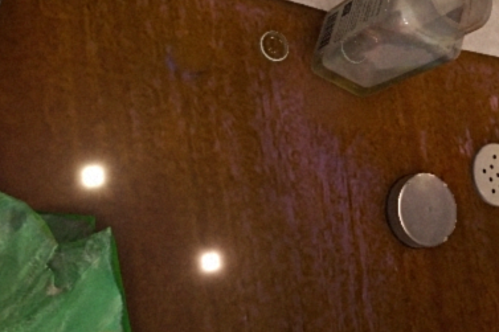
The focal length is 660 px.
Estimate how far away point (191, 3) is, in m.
0.35
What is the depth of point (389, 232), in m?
0.38
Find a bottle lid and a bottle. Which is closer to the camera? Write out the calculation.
Bottle lid: pixel (433, 220), depth ≈ 37.7 cm
Bottle: pixel (373, 33), depth ≈ 31.8 cm
Comparison: 31.8 < 37.7
Closer: bottle
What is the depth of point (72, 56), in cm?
31.6
